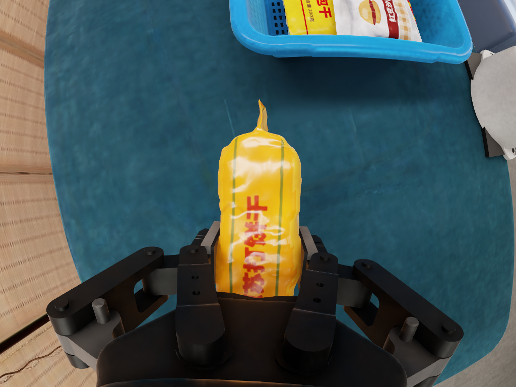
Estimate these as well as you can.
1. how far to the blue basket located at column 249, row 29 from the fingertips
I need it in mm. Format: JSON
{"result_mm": 177}
